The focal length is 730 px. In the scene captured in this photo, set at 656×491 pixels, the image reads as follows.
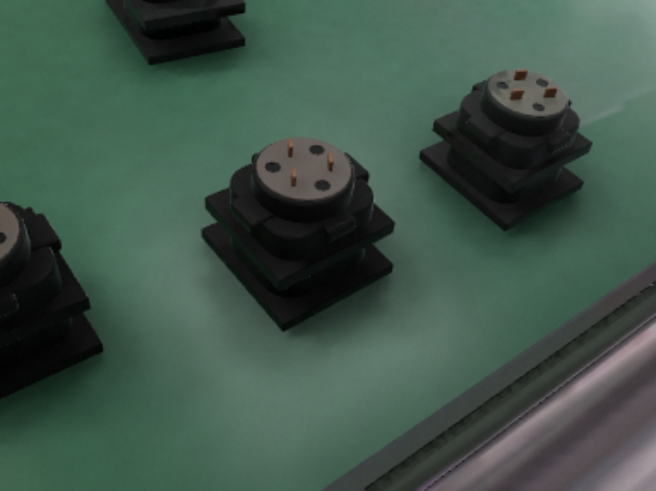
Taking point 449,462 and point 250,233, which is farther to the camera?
point 250,233

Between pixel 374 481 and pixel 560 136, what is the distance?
14.2cm

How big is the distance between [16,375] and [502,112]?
0.520 feet

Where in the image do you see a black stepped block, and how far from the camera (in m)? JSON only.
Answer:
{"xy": [502, 144], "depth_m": 0.230}

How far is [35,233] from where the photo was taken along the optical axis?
0.608ft

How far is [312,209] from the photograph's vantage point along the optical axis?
193 millimetres

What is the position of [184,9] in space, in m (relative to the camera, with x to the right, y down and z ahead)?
(-0.055, -0.090, 0.282)

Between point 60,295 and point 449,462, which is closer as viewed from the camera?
point 449,462

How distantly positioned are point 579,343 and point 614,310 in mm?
14

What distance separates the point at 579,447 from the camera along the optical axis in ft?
0.525

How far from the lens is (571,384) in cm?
16.8

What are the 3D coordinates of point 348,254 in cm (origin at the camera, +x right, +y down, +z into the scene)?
(0.6, 0.2, 20.6)

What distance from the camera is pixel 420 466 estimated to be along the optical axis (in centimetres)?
13.8

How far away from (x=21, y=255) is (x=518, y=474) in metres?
0.123

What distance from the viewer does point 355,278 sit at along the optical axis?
0.217m

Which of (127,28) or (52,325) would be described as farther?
(127,28)

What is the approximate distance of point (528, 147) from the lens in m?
0.228

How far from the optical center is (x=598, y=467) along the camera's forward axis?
0.157 meters
